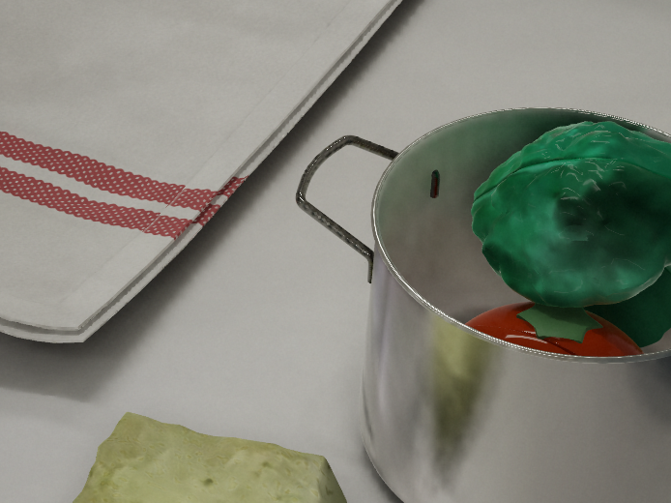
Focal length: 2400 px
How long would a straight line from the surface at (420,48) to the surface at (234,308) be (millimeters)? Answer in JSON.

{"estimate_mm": 135}

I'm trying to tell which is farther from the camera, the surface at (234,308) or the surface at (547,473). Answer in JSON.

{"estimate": "surface at (234,308)"}

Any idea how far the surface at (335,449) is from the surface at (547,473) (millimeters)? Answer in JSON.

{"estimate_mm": 67}

